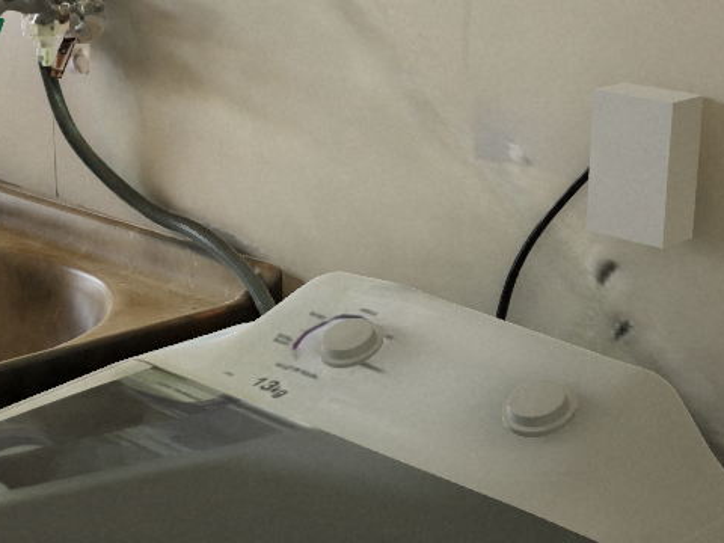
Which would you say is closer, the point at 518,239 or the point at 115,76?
the point at 518,239

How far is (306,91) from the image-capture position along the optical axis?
1.513 metres

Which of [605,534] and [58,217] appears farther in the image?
[58,217]

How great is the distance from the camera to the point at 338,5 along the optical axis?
1462 mm

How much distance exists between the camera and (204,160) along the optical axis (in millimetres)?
1636

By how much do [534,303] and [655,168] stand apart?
0.670ft

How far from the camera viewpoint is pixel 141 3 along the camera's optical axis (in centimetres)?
165.4

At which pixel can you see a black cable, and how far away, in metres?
(510, 284), 1.346 metres

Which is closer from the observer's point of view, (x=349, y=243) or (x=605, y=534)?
(x=605, y=534)

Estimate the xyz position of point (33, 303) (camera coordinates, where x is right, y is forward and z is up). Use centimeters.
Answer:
(-36.1, 179.7, -3.6)

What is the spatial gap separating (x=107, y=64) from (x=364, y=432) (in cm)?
70.0

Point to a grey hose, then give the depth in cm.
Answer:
(141, 205), 169.2 cm

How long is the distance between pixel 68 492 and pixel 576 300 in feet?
1.522

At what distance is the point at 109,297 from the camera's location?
1.658 metres

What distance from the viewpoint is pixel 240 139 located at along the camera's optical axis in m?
1.591

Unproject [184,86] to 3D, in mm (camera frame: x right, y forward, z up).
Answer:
(-177, 1633, 185)

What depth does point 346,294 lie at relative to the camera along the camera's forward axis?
129.8cm

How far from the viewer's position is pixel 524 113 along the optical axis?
134.1 cm

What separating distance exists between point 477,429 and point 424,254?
0.345 m
